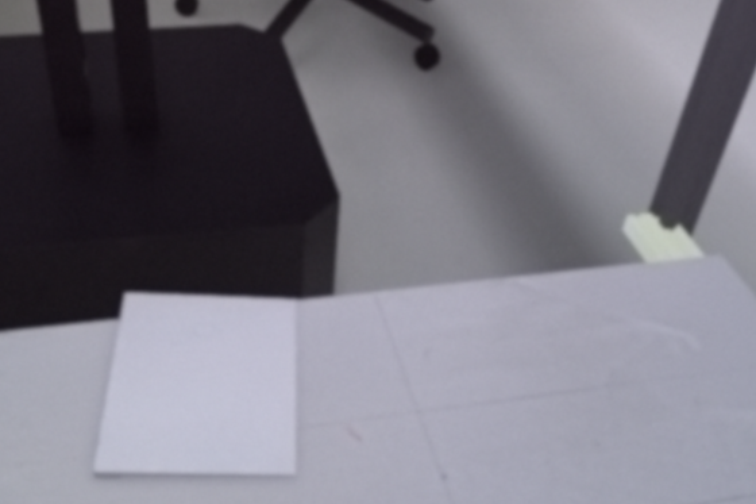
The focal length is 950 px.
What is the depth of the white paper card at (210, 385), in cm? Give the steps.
Physical size: about 10.7 cm
Edges: (108, 384), (295, 386)
Size in the image = sqrt((295 - 108)^2 + (386 - 384)^2) = 187 px
Distance = focal length * physical size / size in the image = 950 * 10.7 / 187 = 54.4 cm
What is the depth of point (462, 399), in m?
0.550
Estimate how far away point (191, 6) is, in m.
2.219
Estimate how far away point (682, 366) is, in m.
0.576
